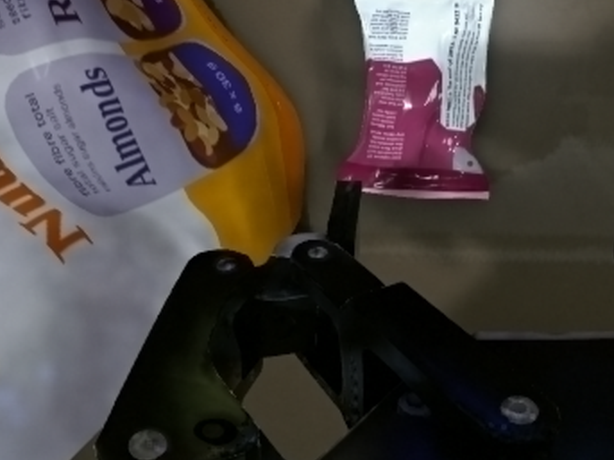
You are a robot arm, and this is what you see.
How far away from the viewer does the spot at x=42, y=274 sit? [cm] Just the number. 15.3
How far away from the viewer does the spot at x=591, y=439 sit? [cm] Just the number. 7.4
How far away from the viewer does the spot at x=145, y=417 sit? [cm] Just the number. 8.0
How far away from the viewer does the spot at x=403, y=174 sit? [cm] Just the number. 29.1
